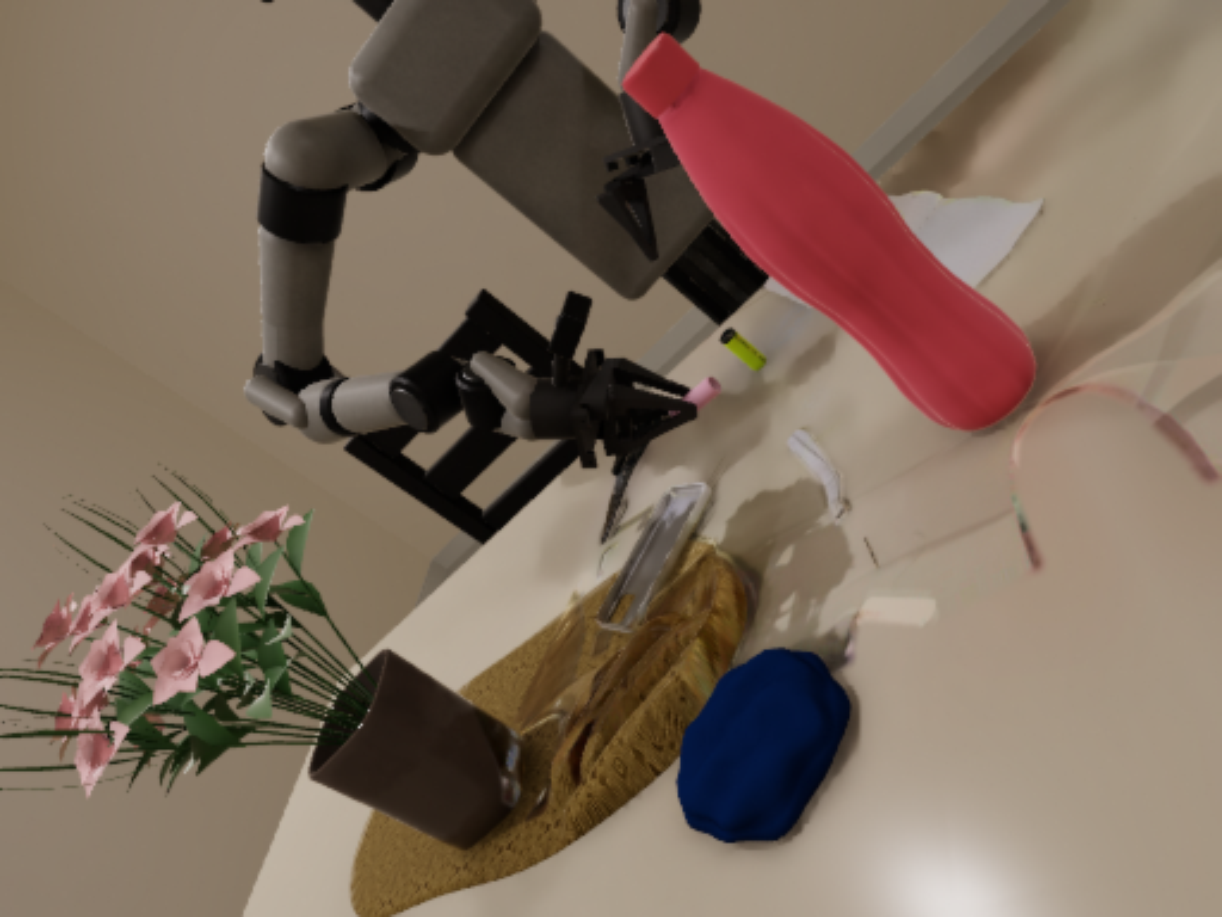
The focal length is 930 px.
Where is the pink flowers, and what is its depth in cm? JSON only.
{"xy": [208, 669], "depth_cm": 58.6}
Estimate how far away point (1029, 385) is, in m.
0.558
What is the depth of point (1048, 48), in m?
0.814
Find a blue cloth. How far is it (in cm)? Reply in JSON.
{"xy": [748, 739], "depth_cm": 53.1}
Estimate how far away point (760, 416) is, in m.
0.834
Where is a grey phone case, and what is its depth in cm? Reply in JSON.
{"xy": [674, 521], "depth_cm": 83.7}
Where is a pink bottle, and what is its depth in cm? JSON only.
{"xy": [729, 130], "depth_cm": 48.5}
